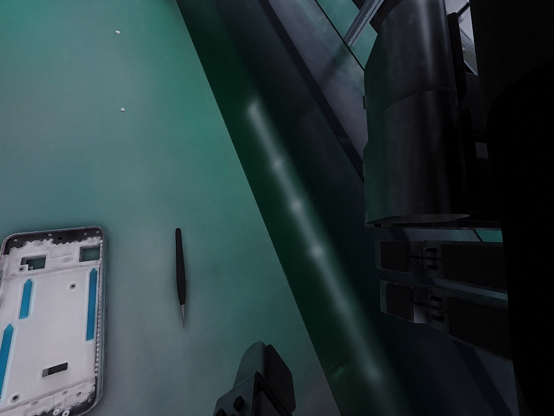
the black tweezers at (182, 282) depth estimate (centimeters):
24.1
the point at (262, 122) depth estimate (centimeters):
43.0
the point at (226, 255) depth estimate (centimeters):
28.2
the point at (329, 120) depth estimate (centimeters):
54.3
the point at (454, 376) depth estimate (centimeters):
35.8
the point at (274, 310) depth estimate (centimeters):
27.7
